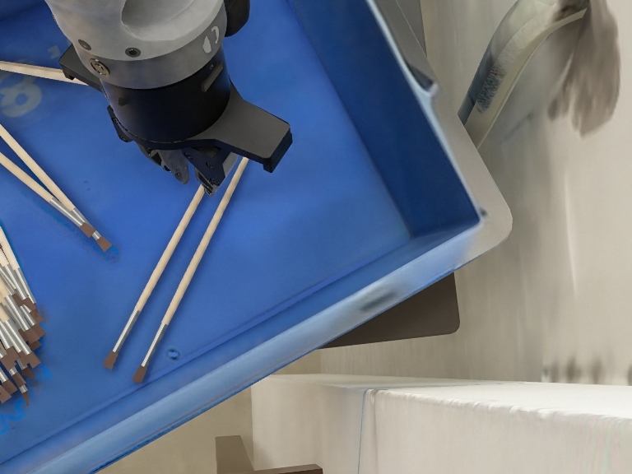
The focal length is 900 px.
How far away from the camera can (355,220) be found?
62.8 centimetres

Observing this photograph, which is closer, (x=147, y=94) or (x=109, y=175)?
(x=147, y=94)

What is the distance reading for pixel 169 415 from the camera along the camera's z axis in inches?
18.90

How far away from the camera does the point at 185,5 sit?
406 millimetres

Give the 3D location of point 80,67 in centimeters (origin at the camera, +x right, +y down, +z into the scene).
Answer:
(-13.4, -9.7, 51.3)

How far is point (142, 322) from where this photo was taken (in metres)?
0.599

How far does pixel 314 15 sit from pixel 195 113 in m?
0.172

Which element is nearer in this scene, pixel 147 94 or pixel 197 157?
pixel 147 94

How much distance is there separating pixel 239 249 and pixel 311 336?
0.136 m

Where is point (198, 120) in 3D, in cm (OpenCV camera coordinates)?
(-6.2, -6.2, 47.8)

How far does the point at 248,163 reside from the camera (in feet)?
2.044

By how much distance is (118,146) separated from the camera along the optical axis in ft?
2.011

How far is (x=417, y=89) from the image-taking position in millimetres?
524

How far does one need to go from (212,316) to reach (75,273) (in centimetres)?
9.5

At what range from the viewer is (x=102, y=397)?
59.0 cm

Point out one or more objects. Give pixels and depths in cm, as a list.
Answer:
- thin wooden sticks (12, 281): 58.7 cm
- pale wooden stick (202, 249): 60.6 cm

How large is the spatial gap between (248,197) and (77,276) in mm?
126
